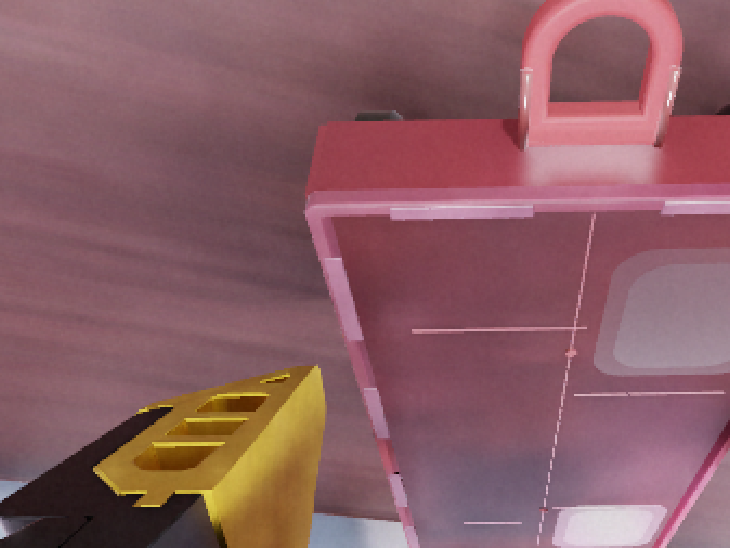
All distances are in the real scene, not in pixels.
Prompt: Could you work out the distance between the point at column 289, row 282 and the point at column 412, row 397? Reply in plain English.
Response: The actual distance between the point at column 289, row 282 and the point at column 412, row 397 is close to 0.06 m.

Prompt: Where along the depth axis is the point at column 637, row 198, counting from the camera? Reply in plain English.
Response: The point at column 637, row 198 is at a depth of 0.08 m.

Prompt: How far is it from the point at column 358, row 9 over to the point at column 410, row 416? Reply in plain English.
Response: The actual distance between the point at column 358, row 9 and the point at column 410, row 416 is close to 0.07 m.

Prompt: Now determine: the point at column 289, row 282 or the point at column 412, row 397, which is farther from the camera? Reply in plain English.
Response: Of the two, the point at column 289, row 282 and the point at column 412, row 397, the farther is the point at column 289, row 282.

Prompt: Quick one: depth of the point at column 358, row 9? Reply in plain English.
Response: In this image, the depth of the point at column 358, row 9 is roughly 0.11 m.

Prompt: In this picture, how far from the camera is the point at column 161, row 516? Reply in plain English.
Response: Relative to the camera, the point at column 161, row 516 sits at a depth of 0.09 m.

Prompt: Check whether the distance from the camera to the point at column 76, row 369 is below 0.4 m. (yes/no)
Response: Yes

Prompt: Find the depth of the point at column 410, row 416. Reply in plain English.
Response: The range from the camera to the point at column 410, row 416 is 0.13 m.

